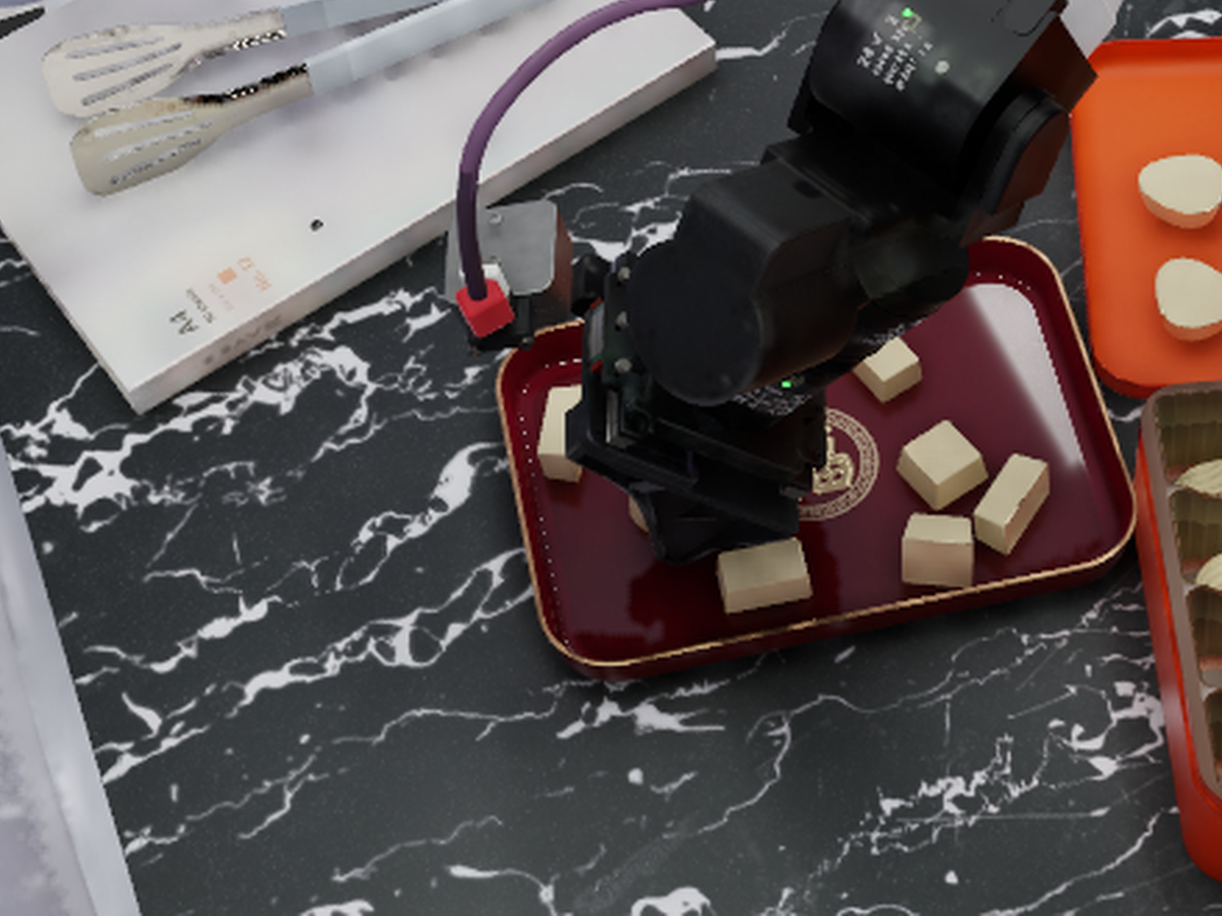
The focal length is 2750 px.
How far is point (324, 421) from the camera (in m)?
1.17
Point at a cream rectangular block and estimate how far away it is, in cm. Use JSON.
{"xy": [1006, 513], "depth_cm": 107.7}
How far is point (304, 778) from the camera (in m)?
1.07
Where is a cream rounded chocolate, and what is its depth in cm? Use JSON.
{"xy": [1181, 293], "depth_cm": 113.7}
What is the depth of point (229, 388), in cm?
118.3
